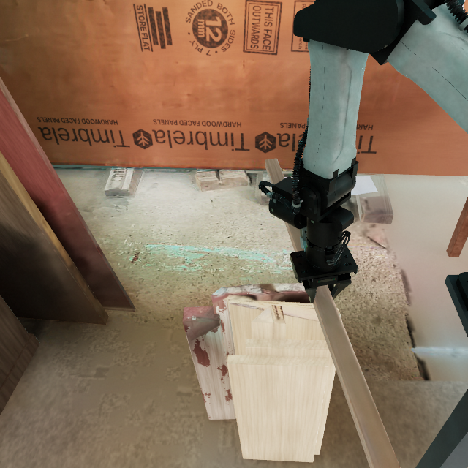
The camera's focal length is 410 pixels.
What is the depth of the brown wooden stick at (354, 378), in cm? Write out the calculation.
Actual size ≈ 3.7 cm
Edges: (340, 384), (363, 375)
Size in the image = √((363 − 340)² + (384 − 375)²) = 25 px
Depth = focal length × actual size / size in the image = 410 × 3.7 / 25 = 60.7 cm
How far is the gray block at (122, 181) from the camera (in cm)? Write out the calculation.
Actual size ≈ 16.5 cm
Edges: (107, 181), (140, 182)
Size in the image = √((140 − 107)² + (182 − 181)²) = 33 px
Depth = focal length × actual size / size in the image = 410 × 16.5 / 33 = 205.0 cm
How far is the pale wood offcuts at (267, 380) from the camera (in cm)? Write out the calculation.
Actual size ≈ 21.3 cm
Edges: (229, 380), (333, 381)
Size in the image = √((333 − 229)² + (381 − 380)²) = 104 px
Depth = focal length × actual size / size in the image = 410 × 21.3 / 104 = 84.0 cm
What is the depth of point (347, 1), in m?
0.39
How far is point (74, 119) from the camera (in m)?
1.99
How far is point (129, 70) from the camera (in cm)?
179.4
